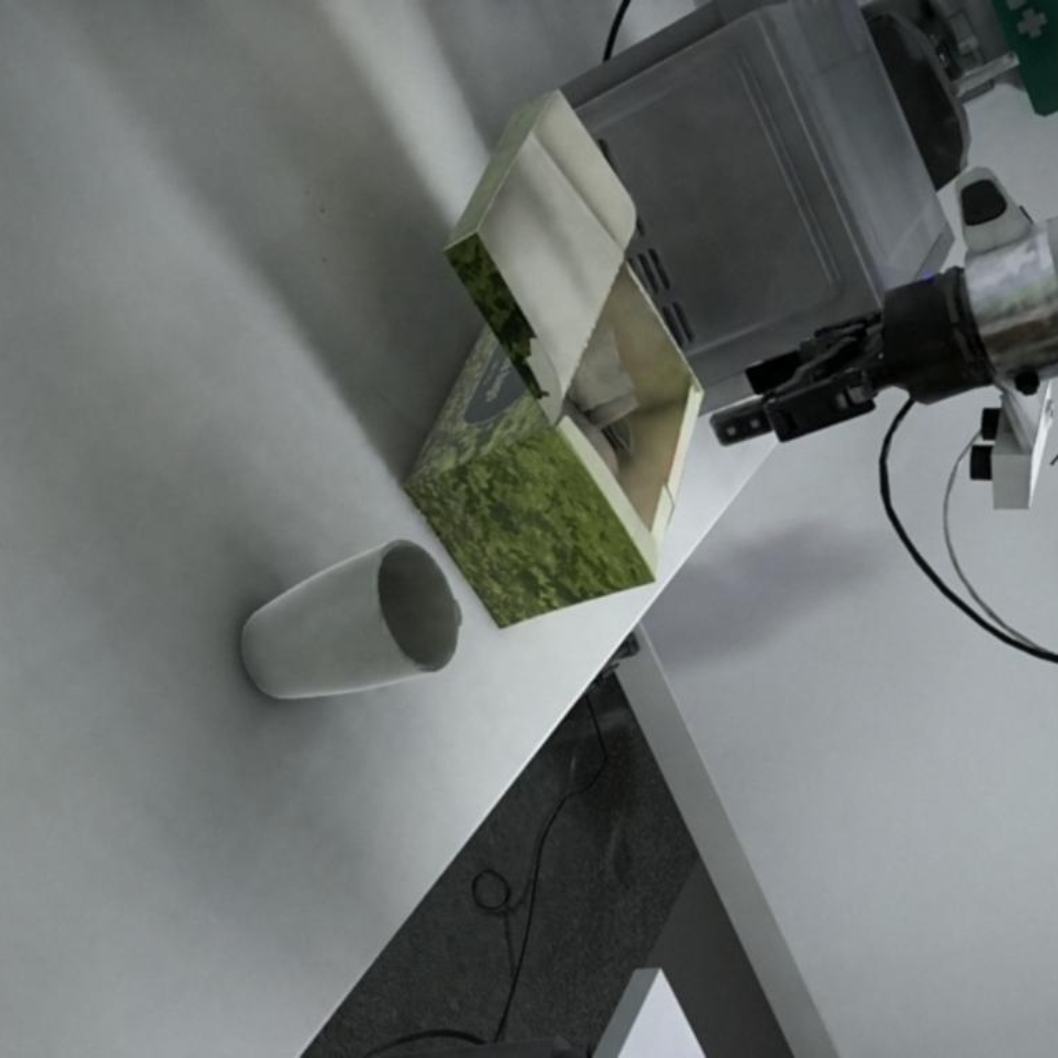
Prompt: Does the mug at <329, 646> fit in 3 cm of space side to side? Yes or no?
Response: no

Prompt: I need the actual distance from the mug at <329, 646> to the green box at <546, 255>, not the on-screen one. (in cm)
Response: 36.1 cm

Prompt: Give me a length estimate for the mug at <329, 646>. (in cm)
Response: 11.6 cm

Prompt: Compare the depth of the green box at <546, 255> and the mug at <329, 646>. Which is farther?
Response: the green box

